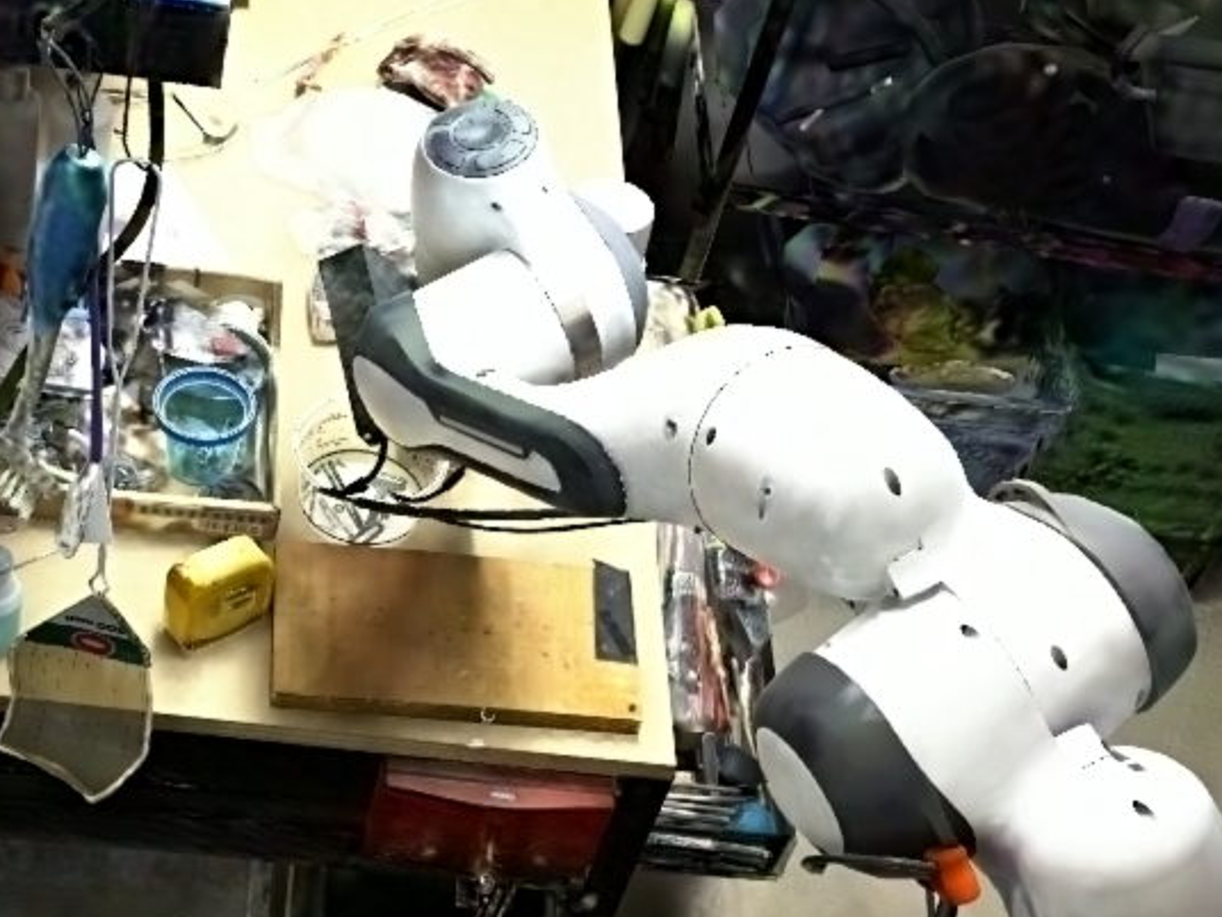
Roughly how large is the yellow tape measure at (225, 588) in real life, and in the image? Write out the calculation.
Actual span: about 8.7 cm
Opposite edges: (162, 618), (273, 566)
Span in pixels = sqrt((273 - 162)^2 + (618 - 566)^2) = 123 px
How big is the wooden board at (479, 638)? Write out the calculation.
Actual span: about 26.5 cm
Opposite edges: (271, 625), (635, 648)
Span in pixels = sqrt((635 - 271)^2 + (648 - 625)^2) = 365 px
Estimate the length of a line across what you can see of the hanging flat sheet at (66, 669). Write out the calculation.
Actual span: about 10.2 cm
Opposite edges: (6, 660), (150, 682)
Span in pixels = sqrt((150 - 6)^2 + (682 - 660)^2) = 146 px
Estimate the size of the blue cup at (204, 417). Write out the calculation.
Actual span: about 9.0 cm
Opposite edges: (204, 367), (204, 485)
Span in pixels = 485 - 367 = 118 px
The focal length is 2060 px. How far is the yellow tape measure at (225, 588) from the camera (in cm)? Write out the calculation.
Depth = focal length * actual span / span in pixels = 2060 * 8.7 / 123 = 145.7 cm
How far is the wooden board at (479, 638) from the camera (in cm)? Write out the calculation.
Depth = focal length * actual span / span in pixels = 2060 * 26.5 / 365 = 149.6 cm
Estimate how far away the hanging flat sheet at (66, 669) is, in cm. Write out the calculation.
Depth = focal length * actual span / span in pixels = 2060 * 10.2 / 146 = 143.9 cm
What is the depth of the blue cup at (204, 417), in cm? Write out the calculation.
Depth = focal length * actual span / span in pixels = 2060 * 9.0 / 118 = 157.1 cm
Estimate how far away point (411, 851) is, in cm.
150.4
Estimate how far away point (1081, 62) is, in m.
2.36
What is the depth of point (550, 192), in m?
1.22
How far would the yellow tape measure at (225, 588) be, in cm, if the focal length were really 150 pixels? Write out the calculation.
Depth = focal length * actual span / span in pixels = 150 * 8.7 / 123 = 10.6 cm
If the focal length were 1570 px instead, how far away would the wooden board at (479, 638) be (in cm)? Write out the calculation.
Depth = focal length * actual span / span in pixels = 1570 * 26.5 / 365 = 114.0 cm
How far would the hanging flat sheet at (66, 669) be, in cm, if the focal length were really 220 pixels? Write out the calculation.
Depth = focal length * actual span / span in pixels = 220 * 10.2 / 146 = 15.4 cm
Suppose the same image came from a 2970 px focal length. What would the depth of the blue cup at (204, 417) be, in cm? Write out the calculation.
Depth = focal length * actual span / span in pixels = 2970 * 9.0 / 118 = 226.5 cm
